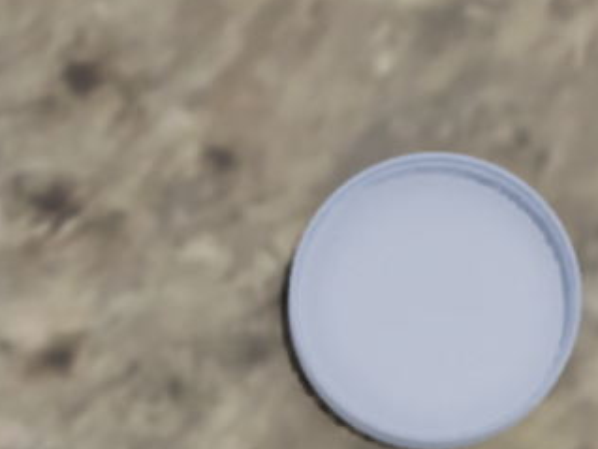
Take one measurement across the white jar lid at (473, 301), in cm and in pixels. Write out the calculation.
True span ~ 6.9 cm
Opposite edges: (287, 301), (580, 301)
Span in pixels = 580 - 287 = 293 px
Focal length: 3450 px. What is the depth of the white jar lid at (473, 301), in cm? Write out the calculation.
Distance = focal length * true span / span in pixels = 3450 * 6.9 / 293 = 81.2 cm
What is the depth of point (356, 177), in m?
0.808
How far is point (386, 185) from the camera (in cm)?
81.9
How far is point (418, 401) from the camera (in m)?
0.811
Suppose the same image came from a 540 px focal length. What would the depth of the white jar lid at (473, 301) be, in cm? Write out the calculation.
Distance = focal length * true span / span in pixels = 540 * 6.9 / 293 = 12.7 cm
